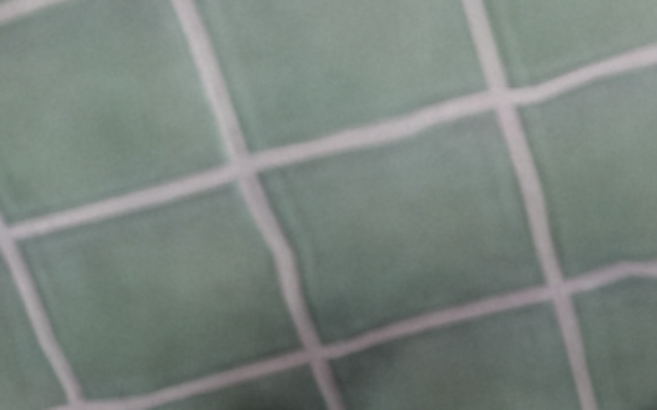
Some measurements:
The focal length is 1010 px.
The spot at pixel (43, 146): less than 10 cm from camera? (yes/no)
No

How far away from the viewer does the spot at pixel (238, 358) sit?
The distance from the camera to the spot at pixel (238, 358) is 19.9 cm.

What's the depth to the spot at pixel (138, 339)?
The distance from the camera to the spot at pixel (138, 339) is 20.1 cm.

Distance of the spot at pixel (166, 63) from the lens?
In camera coordinates, the spot at pixel (166, 63) has a depth of 18.0 cm.

